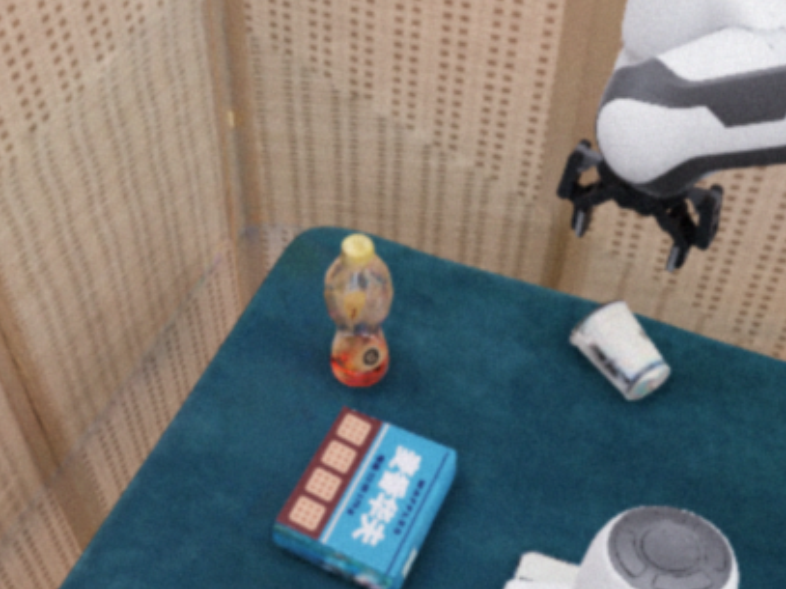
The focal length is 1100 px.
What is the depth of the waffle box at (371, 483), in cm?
117.7
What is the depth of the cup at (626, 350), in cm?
123.1
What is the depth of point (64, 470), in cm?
167.9
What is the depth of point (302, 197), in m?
1.730
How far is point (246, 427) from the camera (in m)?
1.253
